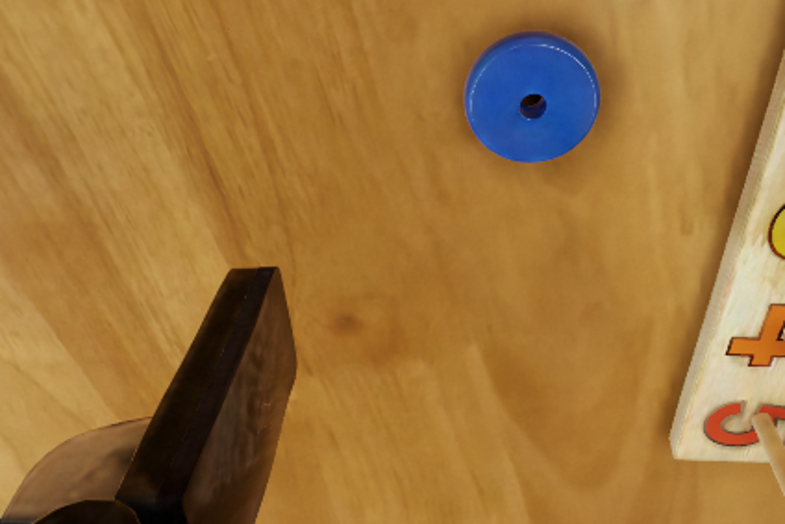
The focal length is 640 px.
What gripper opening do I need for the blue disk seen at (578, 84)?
About 3.7 cm.
